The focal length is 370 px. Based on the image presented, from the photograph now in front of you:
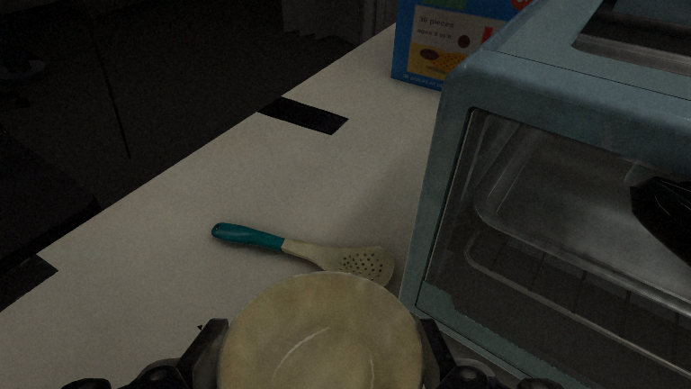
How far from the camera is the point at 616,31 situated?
0.23 m

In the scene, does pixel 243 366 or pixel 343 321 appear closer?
pixel 243 366

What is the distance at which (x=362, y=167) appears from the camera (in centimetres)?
40.1

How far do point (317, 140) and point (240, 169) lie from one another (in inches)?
3.81

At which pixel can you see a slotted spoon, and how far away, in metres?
(318, 255), 0.307 metres

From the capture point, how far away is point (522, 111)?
0.423 feet

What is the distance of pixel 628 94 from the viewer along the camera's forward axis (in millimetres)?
116

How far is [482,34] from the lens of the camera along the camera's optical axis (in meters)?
0.45

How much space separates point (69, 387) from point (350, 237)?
0.24 metres

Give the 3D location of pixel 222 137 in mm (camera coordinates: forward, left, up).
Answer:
(439, 146, 68)

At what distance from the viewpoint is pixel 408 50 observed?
1.680ft

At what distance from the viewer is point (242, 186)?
37.7cm

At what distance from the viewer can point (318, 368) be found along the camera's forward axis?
17.7cm

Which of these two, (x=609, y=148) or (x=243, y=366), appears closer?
(x=609, y=148)

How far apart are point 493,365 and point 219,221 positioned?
0.832 ft

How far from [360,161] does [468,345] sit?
0.753ft

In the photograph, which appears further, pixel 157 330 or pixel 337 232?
pixel 337 232

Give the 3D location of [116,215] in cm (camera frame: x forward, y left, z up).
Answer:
(34.7, 21.5, -2.0)
